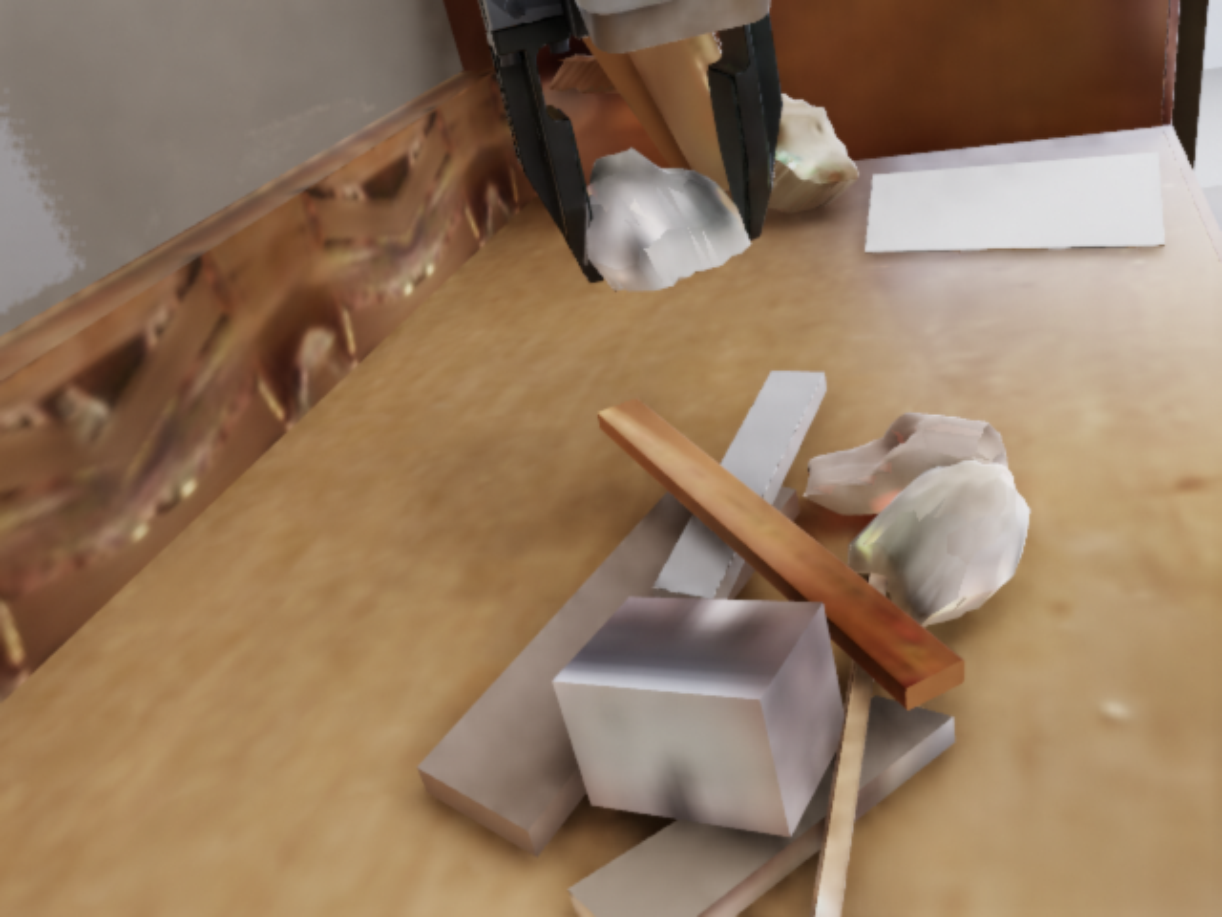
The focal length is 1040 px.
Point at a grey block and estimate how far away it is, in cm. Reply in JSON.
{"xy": [716, 746], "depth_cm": 21.2}
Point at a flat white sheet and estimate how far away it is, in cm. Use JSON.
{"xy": [1014, 222], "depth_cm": 49.4}
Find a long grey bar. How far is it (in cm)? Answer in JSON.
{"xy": [779, 444], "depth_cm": 33.7}
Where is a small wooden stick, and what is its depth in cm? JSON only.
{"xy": [825, 877], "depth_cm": 20.0}
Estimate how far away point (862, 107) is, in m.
0.620
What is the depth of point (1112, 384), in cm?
36.1
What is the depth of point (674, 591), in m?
0.283
